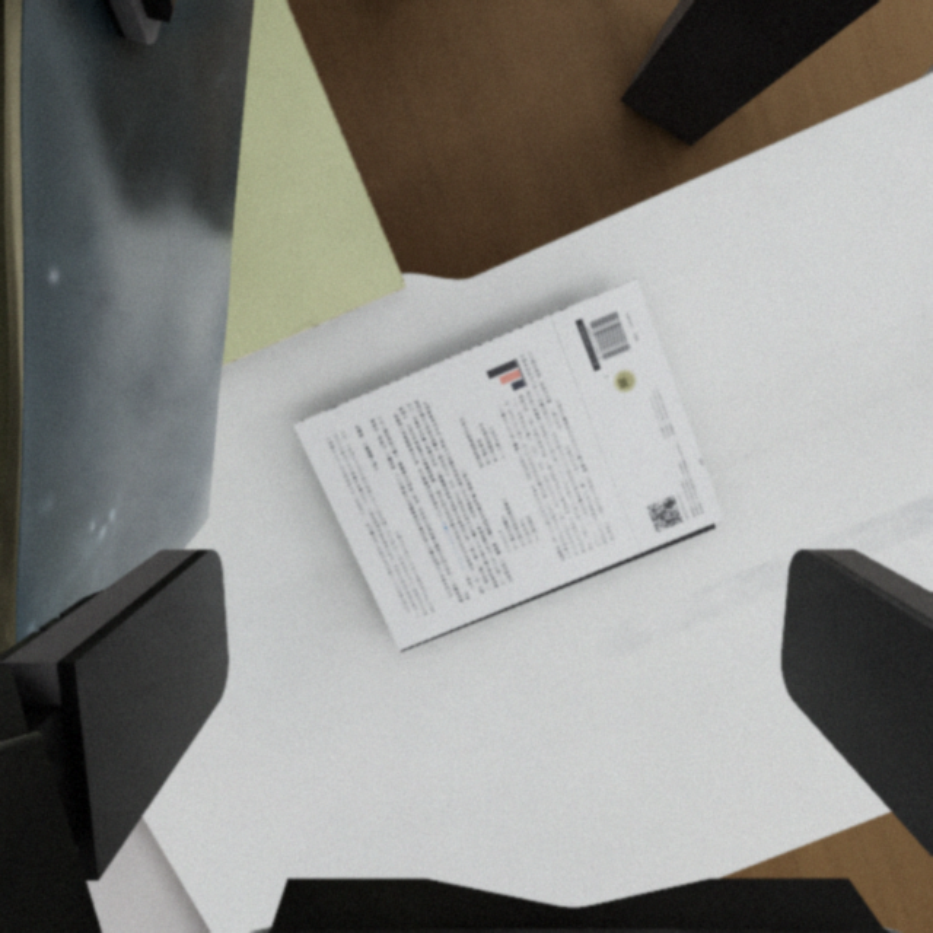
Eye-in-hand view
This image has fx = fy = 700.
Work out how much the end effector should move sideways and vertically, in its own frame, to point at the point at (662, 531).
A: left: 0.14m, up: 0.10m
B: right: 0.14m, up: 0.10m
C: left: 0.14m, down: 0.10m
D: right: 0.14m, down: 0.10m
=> D
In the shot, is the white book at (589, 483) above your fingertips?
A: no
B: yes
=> B
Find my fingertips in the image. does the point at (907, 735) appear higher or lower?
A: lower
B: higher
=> A
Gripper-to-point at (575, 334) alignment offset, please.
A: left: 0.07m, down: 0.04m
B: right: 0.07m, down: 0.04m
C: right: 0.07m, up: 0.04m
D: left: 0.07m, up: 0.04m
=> C
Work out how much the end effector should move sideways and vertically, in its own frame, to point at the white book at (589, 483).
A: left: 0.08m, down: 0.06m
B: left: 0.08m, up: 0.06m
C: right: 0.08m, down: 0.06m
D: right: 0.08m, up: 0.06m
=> C
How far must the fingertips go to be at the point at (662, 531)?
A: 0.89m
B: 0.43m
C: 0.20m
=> B
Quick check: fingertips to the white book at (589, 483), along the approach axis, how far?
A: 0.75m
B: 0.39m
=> B
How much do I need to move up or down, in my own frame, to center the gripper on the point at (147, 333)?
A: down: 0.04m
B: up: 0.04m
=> B
